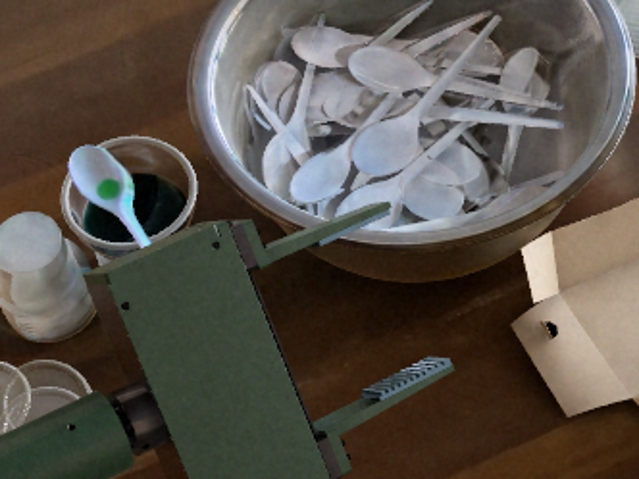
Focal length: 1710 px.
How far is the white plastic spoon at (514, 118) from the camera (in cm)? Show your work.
Actual size ≈ 9.7 cm
Endpoints: (427, 111), (563, 122)
Apparent size = sqrt((563 - 427)^2 + (122 - 111)^2) = 136 px
Distance from the camera = focal length * actual size / apparent size = 1710 * 9.7 / 136 = 122.0 cm
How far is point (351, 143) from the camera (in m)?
1.218
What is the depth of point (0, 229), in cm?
118.7
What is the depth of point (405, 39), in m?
1.285
